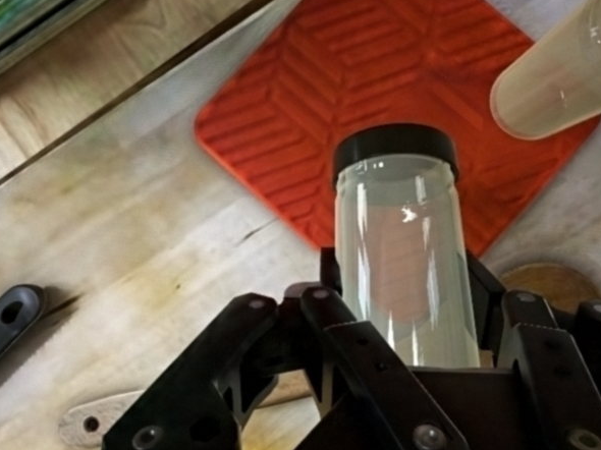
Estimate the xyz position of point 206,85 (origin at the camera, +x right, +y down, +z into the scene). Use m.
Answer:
(-0.060, -0.089, 0.251)

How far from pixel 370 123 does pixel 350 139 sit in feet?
0.330

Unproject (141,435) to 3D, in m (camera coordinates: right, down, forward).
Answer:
(-0.028, 0.037, 0.071)

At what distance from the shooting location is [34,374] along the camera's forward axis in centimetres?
24.8

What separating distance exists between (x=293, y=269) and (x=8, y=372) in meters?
0.185

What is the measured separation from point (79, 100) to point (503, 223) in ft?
1.031

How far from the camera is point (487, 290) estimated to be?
12.7cm

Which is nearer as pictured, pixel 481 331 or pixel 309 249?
pixel 481 331

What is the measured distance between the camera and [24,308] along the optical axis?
232 millimetres

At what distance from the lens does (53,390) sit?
0.812 feet

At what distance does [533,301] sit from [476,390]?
4.4 centimetres

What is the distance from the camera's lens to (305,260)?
0.807ft

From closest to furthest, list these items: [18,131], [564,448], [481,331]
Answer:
1. [564,448]
2. [481,331]
3. [18,131]

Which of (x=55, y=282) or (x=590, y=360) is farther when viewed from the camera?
(x=55, y=282)

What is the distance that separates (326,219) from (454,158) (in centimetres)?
10.4

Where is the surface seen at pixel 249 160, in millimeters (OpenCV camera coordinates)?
(-31, -40, 244)

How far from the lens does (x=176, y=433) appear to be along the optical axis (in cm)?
7.2

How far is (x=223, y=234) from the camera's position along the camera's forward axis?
0.248 metres

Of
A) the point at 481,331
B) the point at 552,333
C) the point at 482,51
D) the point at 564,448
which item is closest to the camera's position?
the point at 564,448

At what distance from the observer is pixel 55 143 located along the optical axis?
12.12 inches

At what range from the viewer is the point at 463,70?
243 millimetres

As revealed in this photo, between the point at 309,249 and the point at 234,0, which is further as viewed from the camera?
the point at 234,0

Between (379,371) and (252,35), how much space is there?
9.11 inches
